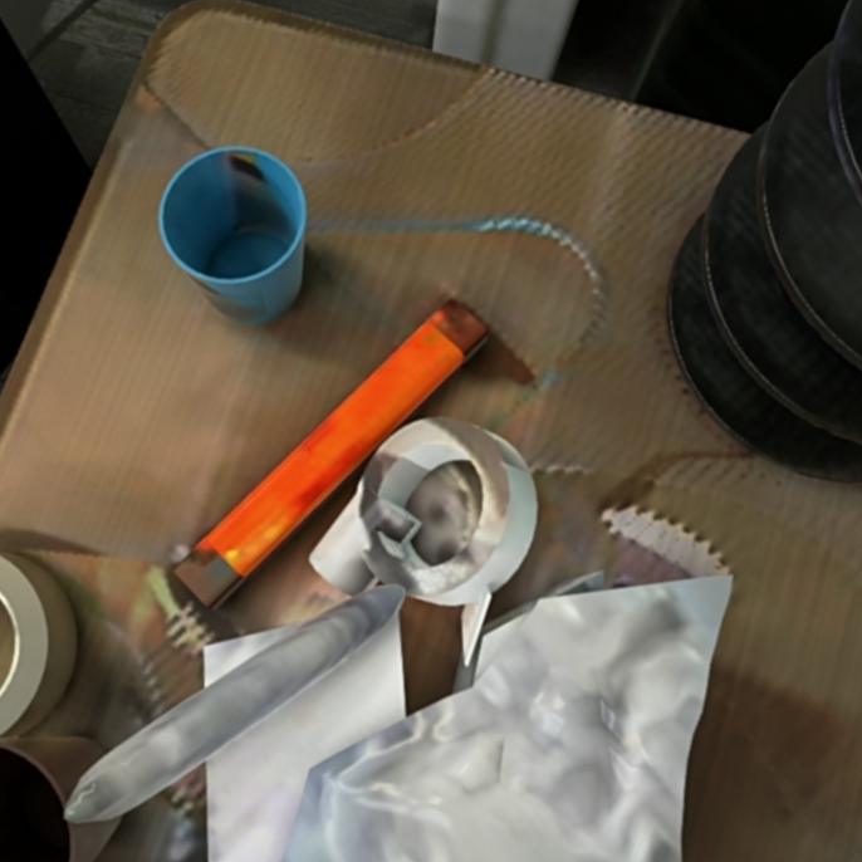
How far should the jaws open to grab the small cyan cup @ (x=256, y=216)? Reply in plain English. -> Around 7.5 centimeters, I'd say.
What's the z-distance of the small cyan cup @ (x=256, y=216) from the camera? Reply in plain English. -> 53.3 centimeters from the camera.
